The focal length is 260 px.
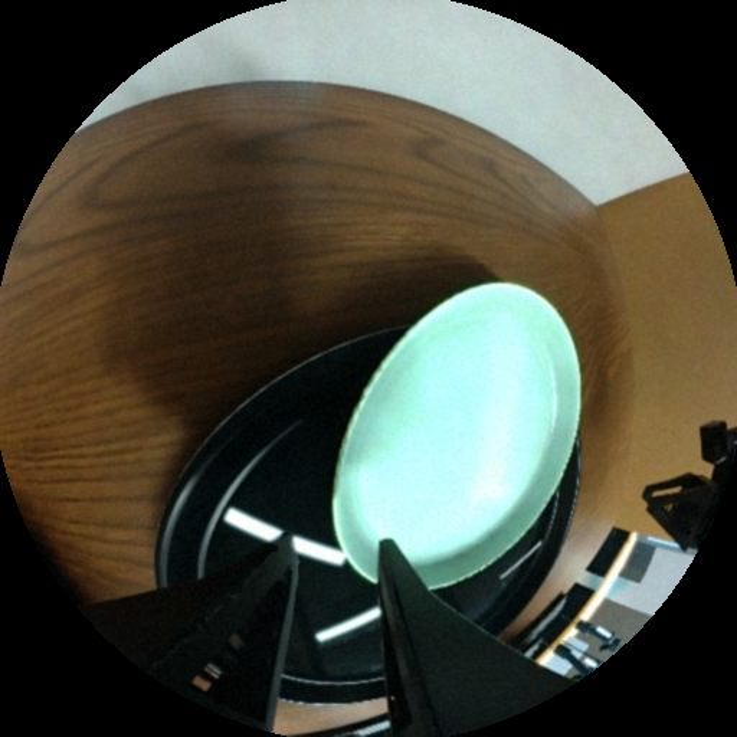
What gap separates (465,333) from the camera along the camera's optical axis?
12.2cm

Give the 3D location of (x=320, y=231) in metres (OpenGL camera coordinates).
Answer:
(-0.026, 0.073, -0.123)

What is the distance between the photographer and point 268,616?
0.147ft

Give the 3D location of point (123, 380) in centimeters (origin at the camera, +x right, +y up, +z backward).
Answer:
(-11.7, -0.6, -8.5)

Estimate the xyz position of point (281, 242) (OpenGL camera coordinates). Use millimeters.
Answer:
(-44, 64, -116)

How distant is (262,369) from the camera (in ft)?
0.37

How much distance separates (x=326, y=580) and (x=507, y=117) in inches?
18.12

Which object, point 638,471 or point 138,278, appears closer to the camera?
point 138,278

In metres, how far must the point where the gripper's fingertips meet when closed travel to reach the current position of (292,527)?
0.05

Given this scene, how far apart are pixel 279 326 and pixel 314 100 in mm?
190

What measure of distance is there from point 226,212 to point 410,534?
0.20 m

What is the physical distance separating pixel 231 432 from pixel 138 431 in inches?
2.34

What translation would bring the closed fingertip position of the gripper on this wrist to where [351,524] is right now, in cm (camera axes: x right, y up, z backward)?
(0.2, -1.6, -3.9)

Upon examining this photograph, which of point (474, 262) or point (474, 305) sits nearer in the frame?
point (474, 305)

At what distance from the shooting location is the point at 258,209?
111mm

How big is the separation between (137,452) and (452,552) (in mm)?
201

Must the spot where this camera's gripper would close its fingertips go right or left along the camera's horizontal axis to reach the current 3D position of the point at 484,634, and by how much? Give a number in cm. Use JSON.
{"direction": "right", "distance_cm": 2.7}

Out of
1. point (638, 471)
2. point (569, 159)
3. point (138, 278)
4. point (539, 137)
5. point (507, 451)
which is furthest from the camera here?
point (638, 471)

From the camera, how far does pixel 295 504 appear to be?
4.39 inches

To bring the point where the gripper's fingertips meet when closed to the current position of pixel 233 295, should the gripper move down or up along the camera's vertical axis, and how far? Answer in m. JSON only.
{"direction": "up", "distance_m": 0.093}

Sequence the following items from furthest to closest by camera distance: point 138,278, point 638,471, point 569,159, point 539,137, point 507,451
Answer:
point 638,471, point 569,159, point 539,137, point 507,451, point 138,278

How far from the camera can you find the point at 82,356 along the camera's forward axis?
0.07 meters

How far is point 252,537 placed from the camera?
10.2 centimetres

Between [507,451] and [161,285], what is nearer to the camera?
[161,285]

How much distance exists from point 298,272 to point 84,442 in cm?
15.0

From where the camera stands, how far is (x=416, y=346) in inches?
4.44

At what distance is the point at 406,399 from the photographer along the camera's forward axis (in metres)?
0.12
